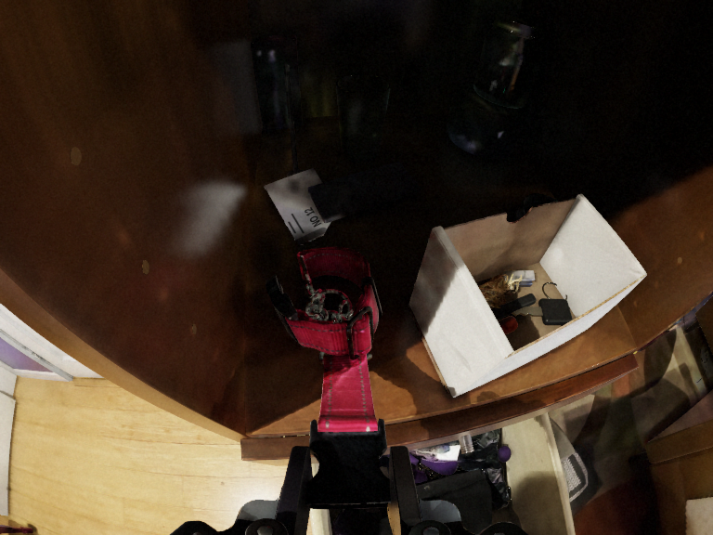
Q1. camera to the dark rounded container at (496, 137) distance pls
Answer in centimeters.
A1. It's roughly 33.6cm from the lens.

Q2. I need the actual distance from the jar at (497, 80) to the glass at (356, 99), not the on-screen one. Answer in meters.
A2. roughly 0.167m

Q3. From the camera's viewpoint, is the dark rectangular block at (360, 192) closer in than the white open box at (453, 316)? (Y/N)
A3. N

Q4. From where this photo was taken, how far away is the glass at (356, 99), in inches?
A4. It's roughly 11.1in from the lens.

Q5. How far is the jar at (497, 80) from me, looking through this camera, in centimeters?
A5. 30.4cm or so.

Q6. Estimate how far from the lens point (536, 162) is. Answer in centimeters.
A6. 35.6cm from the camera.

